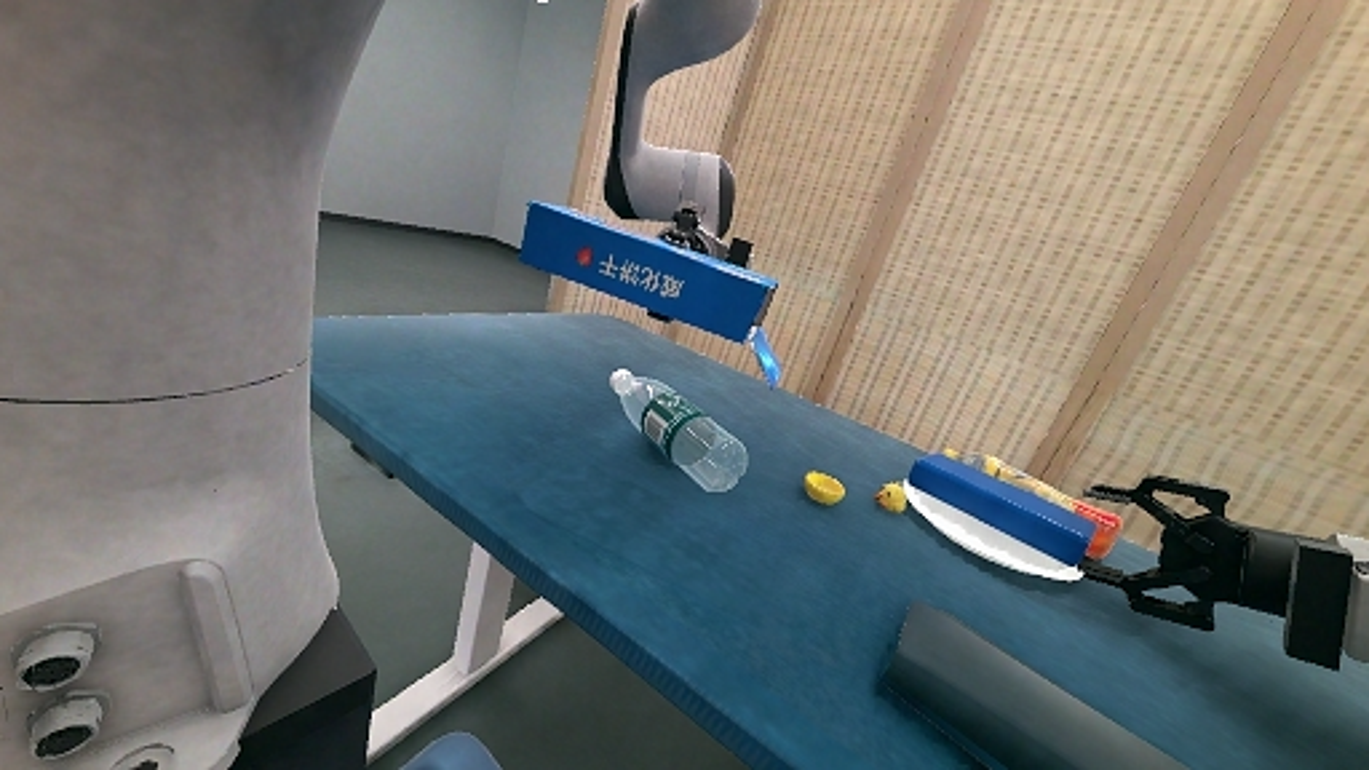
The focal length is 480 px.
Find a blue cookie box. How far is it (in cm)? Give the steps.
Pixel: (594, 266)
Opposite edges: (529, 210), (764, 330)
Size in the image = √((764 − 529)² + (330 − 210)²) = 264 px
Real size ≈ 23.2 cm
Depth = focal length × real size ÷ size in the image = 480 × 23.2 ÷ 264 = 42.2 cm
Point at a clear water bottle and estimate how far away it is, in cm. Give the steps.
Pixel: (643, 402)
Opposite edges: (660, 450), (697, 407)
Size in the image = √((697 − 660)² + (450 − 407)²) = 57 px
Real size ≈ 6.2 cm
Depth = focal length × real size ÷ size in the image = 480 × 6.2 ÷ 57 = 52.2 cm
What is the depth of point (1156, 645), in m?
0.47
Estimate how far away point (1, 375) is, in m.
0.13
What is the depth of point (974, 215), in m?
1.00
